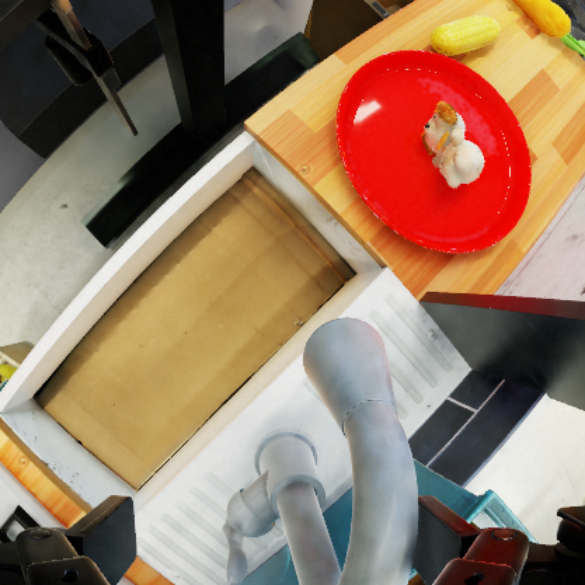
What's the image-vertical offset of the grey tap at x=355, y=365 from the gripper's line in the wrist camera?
up 0.051 m
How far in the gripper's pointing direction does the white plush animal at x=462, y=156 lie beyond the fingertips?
roughly 0.110 m
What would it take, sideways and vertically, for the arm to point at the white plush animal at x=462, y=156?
right 0.135 m and up 0.199 m
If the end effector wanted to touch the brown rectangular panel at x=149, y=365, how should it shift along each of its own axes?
left 0.121 m, up 0.053 m and forward 0.258 m
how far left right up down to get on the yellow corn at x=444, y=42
right 0.149 m and up 0.329 m
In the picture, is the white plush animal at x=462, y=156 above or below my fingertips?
above
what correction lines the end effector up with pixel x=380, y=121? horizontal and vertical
right 0.088 m and up 0.249 m
